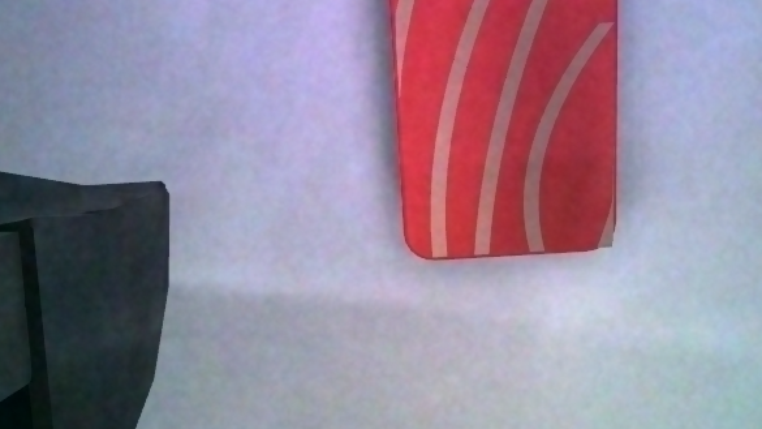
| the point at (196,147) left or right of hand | left |
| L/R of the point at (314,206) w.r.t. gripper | left |
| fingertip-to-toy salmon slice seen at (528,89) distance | 4 cm |
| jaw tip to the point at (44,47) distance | 8 cm |
